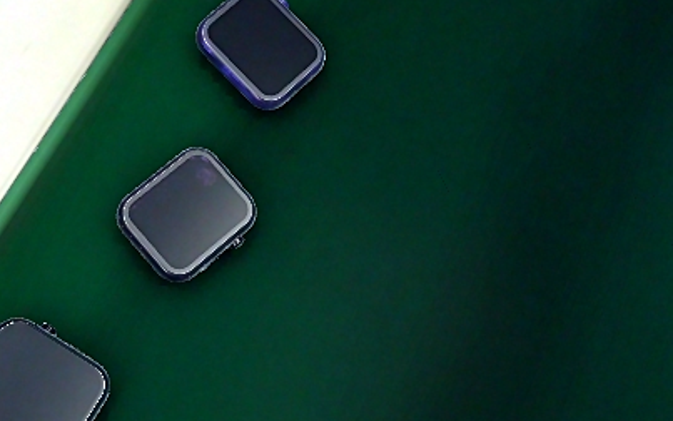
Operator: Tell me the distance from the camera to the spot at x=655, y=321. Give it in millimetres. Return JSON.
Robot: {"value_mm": 451}
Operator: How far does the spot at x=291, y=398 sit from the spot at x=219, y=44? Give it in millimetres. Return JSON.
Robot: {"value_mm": 141}
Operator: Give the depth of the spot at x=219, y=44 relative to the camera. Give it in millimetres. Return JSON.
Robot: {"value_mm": 414}
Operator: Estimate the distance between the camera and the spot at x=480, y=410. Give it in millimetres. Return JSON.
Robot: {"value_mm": 419}
